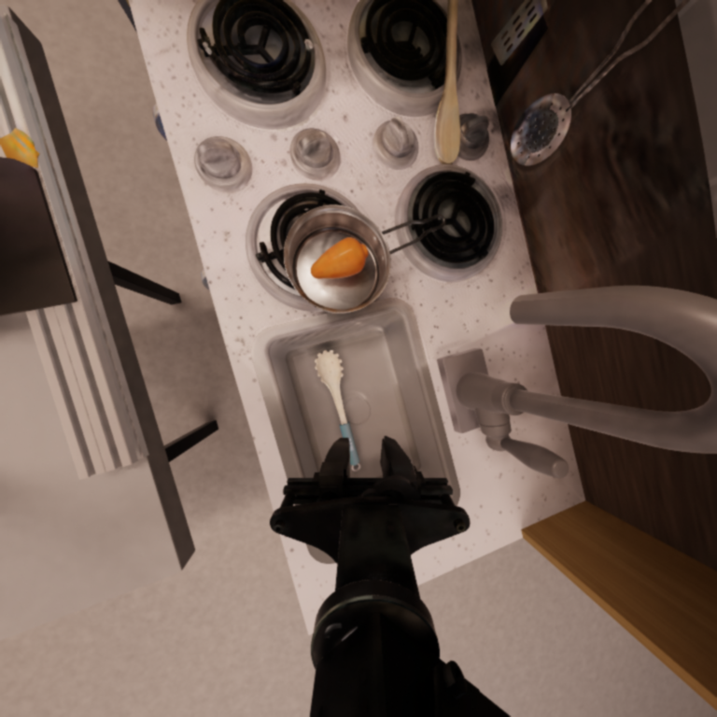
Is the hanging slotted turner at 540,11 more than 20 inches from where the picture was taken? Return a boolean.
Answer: false
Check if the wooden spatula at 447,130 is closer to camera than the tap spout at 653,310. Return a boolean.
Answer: false
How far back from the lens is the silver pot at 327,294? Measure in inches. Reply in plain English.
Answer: In this image, the depth of the silver pot at 327,294 is roughly 8.8 inches.
